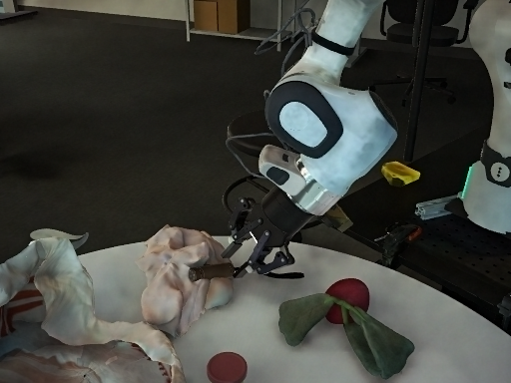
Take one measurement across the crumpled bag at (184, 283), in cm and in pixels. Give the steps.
Real size ≈ 14.8 cm
Endpoints: (151, 237), (204, 311)
Size in the image = √((204 - 151)² + (311 - 237)²) = 91 px
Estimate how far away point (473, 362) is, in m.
0.74
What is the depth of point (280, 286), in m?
0.88
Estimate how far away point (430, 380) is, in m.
0.71
